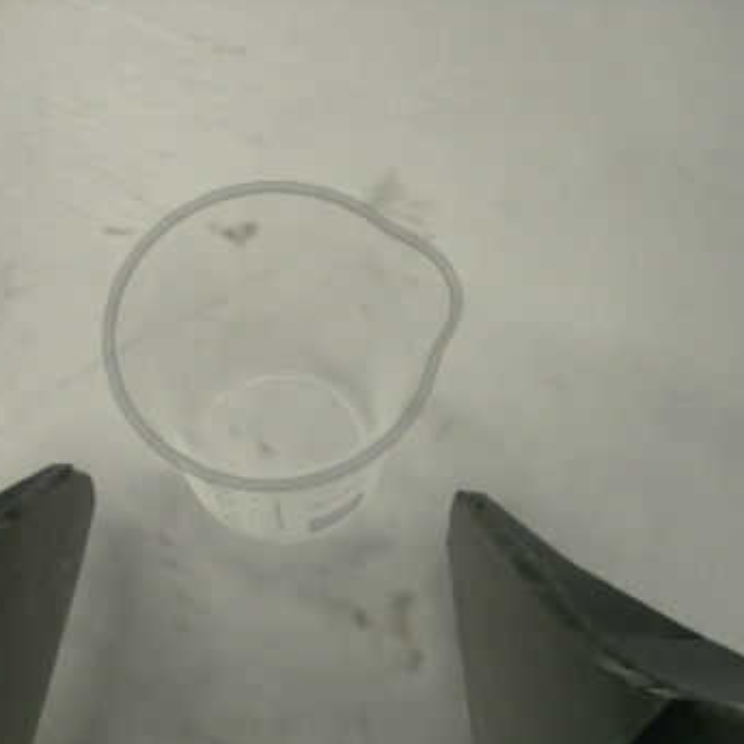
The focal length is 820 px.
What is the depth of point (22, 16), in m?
0.217
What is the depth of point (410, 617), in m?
0.166
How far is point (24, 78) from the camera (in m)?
0.210
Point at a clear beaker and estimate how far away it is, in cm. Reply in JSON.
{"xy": [264, 363], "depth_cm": 18.0}
